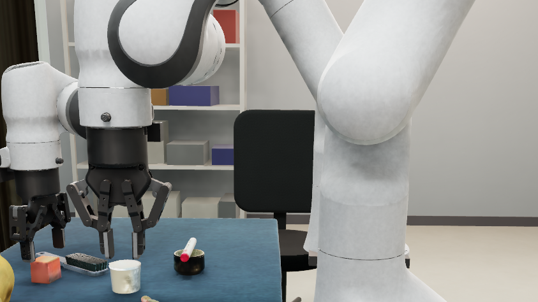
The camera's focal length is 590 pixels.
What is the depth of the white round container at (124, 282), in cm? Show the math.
True span ≈ 5.0 cm
Opposite edges: (111, 281), (140, 280)
Apparent span = sqrt((140 - 111)^2 + (281 - 280)^2) = 29 px
Depth = focal length * true span / apparent span = 590 * 5.0 / 29 = 101.7 cm
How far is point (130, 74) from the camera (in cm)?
61.3
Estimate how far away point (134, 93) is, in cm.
70.3
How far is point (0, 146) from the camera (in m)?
1.80
